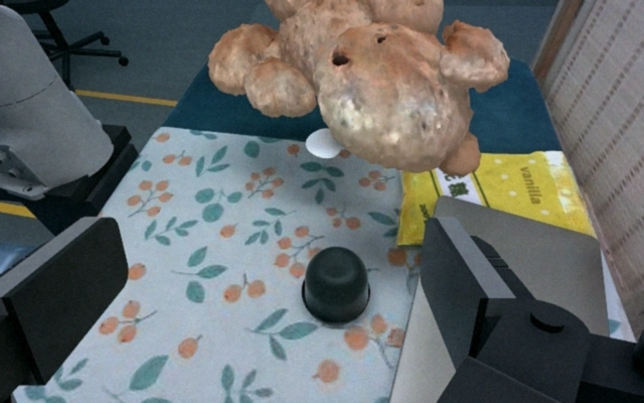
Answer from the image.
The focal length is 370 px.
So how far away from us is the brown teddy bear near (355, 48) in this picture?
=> 34.0 cm
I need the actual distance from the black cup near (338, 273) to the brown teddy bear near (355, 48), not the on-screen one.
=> 22.8 cm
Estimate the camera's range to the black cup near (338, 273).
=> 40.8 cm
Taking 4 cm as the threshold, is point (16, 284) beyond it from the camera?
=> yes
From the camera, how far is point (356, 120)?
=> 33.2 cm
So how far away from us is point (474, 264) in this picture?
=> 7.8 cm
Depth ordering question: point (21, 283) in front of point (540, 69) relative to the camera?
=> yes
